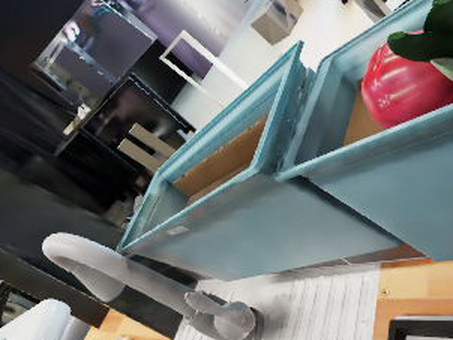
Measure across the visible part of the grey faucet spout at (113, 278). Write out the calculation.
Real size ≈ 15.1 cm
Endpoints: (43, 244), (191, 316)
Size in pixels = √((191 - 43)² + (316 - 244)²) = 165 px
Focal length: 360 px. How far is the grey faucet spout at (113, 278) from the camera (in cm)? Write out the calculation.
Distance = focal length × real size / size in pixels = 360 × 15.1 / 165 = 32.9 cm
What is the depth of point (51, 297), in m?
0.700
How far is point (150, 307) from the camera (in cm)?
49.2
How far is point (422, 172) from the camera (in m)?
0.155
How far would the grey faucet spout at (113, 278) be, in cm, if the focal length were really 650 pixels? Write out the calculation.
Distance = focal length × real size / size in pixels = 650 × 15.1 / 165 = 59.5 cm
